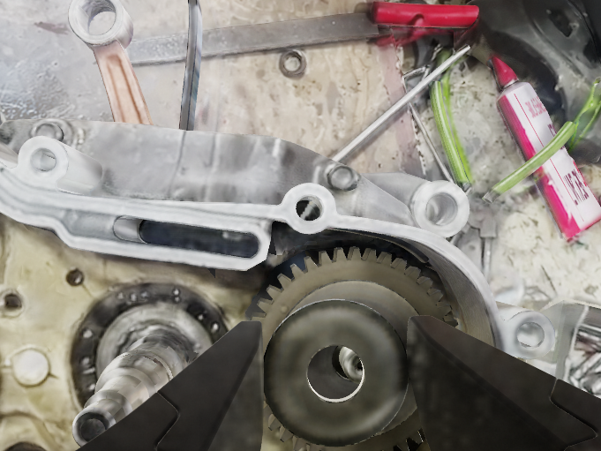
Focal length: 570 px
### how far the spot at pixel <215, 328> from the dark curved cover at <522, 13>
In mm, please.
roughly 297 mm

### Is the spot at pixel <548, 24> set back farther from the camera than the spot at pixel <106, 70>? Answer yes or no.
Yes.

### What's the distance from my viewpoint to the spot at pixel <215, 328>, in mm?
168 mm, roughly.

